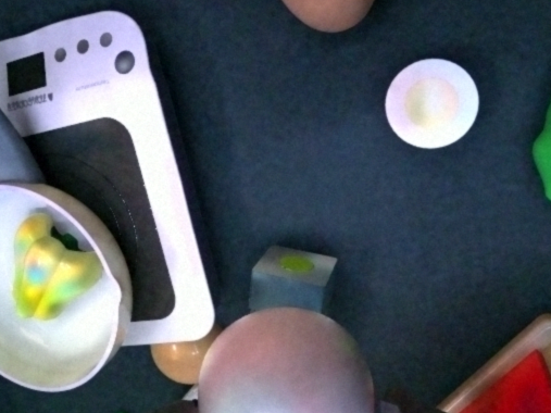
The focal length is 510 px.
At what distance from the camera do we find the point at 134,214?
0.27 metres

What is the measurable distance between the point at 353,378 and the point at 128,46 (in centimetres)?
20.5

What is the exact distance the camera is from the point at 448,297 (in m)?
0.27

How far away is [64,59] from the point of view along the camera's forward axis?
26.3cm

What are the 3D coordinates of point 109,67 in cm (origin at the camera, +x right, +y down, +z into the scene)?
(-8.4, -7.0, 25.3)

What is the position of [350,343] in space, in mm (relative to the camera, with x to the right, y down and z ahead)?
(16, 30, 113)

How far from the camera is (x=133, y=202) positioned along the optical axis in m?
0.27

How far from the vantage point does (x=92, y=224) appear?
0.822ft

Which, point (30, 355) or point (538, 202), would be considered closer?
point (538, 202)

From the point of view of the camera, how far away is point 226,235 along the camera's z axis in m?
0.30

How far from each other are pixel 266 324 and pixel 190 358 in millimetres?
207

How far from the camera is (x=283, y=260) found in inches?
10.67

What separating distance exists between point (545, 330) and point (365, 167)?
116 millimetres

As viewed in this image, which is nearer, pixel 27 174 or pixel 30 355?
pixel 27 174

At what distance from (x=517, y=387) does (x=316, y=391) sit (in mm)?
187

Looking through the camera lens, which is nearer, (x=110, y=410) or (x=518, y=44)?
(x=518, y=44)

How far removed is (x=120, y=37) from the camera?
252 millimetres
